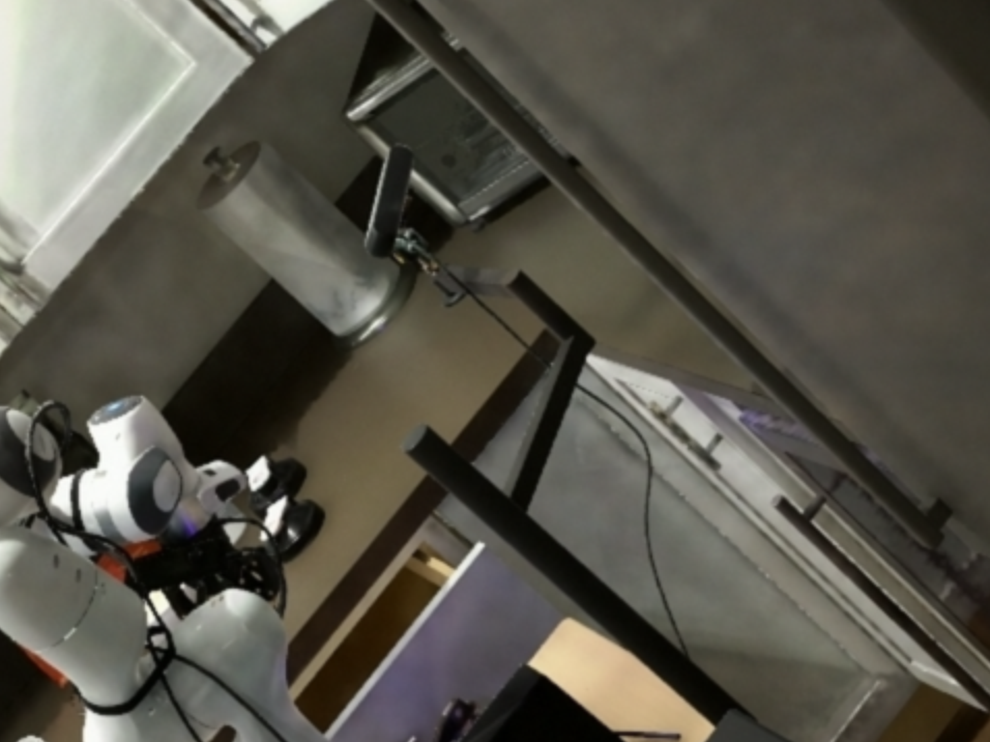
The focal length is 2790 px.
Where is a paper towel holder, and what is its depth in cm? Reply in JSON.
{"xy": [409, 282], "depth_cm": 399.8}
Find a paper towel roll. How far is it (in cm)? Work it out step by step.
Location: (307, 264)
Opposite edges: (232, 176), (376, 310)
Size in pixels = √((376 - 232)² + (310 - 176)²) = 197 px
Real size ≈ 28.8 cm
Distance from the camera = focal length · real size / size in pixels = 2790 · 28.8 / 197 = 407.9 cm
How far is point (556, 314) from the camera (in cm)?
286.6
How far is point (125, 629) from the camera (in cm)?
285.9
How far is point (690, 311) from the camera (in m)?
2.543
